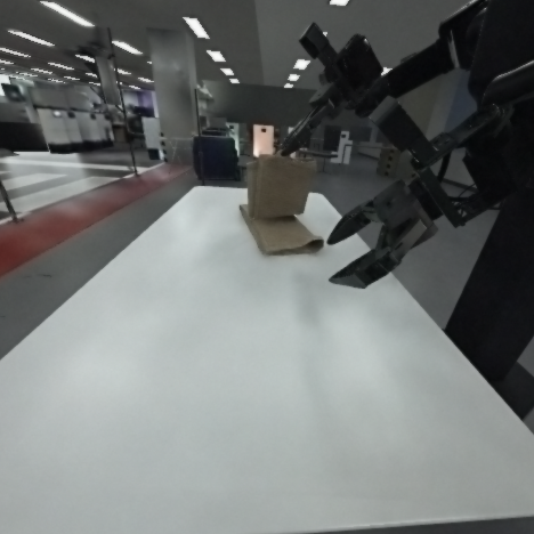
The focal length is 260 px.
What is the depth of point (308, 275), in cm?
54.2
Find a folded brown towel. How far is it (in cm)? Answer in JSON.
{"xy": [268, 207], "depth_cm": 73.4}
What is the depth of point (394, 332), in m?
0.40
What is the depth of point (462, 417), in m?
0.29
